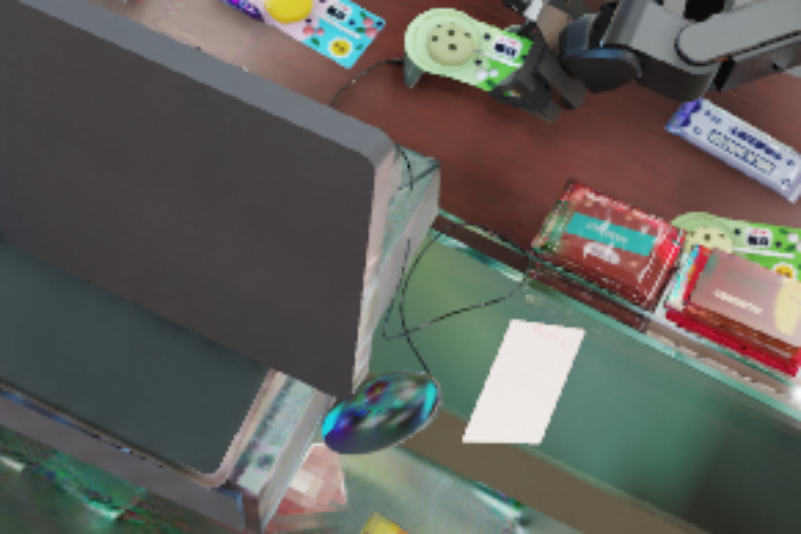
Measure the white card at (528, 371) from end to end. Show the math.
Real size ≈ 13.2 cm
Edge pixels: (500, 442), (547, 324)
Apparent size = sqrt((547 - 500)^2 + (442 - 324)^2) = 127 px
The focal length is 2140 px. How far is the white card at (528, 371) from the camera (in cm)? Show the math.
Distance from the camera = focal length * real size / apparent size = 2140 * 13.2 / 127 = 222.4 cm
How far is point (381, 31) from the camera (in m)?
2.434
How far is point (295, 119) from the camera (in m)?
1.615
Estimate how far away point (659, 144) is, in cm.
236.9
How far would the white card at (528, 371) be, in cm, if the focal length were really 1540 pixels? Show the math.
Distance from the camera = focal length * real size / apparent size = 1540 * 13.2 / 127 = 160.1 cm
